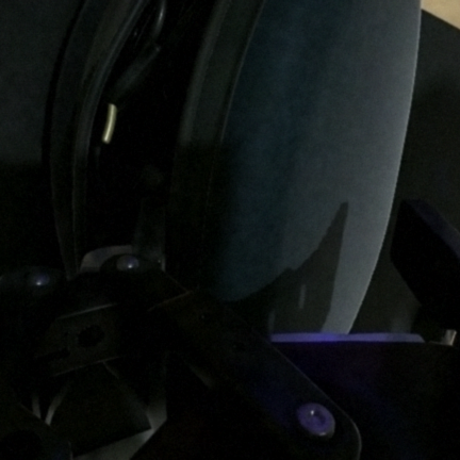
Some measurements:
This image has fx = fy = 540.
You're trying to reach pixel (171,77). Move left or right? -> Left, that's it.
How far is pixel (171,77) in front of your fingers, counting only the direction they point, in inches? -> 0.8 in or so.
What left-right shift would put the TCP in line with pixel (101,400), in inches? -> About 2.8 in to the left.
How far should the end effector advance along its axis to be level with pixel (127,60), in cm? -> About 3.9 cm, forward only.
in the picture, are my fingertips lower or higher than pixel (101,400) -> In the picture, the fingertips appear higher than pixel (101,400).
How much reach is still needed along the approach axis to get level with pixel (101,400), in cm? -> I'd say 4.5 cm.
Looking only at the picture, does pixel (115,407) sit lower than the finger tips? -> Yes.
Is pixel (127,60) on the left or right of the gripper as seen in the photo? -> Left, no doubt.
